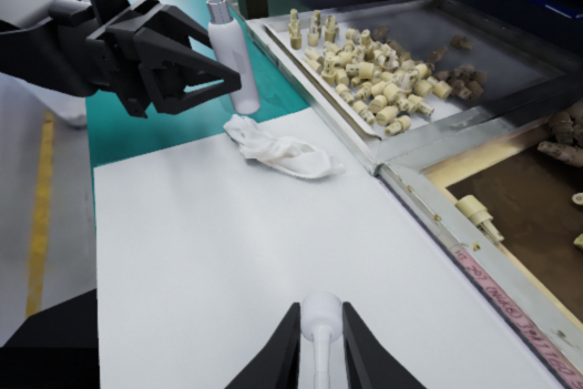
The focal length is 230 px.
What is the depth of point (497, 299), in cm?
19.2
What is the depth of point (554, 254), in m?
0.224
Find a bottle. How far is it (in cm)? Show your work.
Pixel: (239, 60)
Edges: (217, 61), (248, 50)
Size in pixels = √((248 − 217)² + (61 − 50)²) = 33 px
Physical size ≈ 3.0 cm
Depth = focal length × physical size / size in pixels = 230 × 3.0 / 33 = 20.9 cm
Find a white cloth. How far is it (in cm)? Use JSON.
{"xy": [296, 162], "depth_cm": 26.8}
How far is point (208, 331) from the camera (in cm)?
18.7
